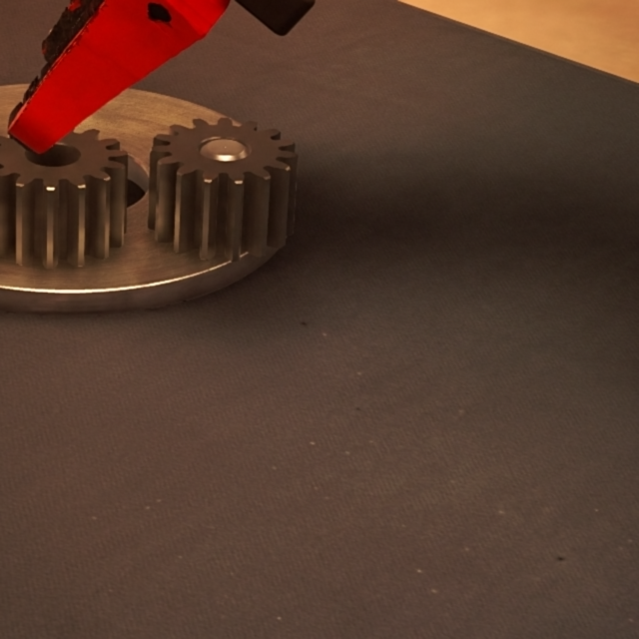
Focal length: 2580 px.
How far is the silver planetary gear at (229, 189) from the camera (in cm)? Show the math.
Actual size ≈ 4.2 cm
Endpoints: (148, 185), (295, 193)
Size in the image = √((295 − 148)² + (193 − 185)²) = 147 px
Depth = focal length × actual size ÷ size in the image = 2580 × 4.2 ÷ 147 = 73.7 cm
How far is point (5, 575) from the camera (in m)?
0.607
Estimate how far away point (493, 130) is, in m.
0.836
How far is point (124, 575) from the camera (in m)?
0.610
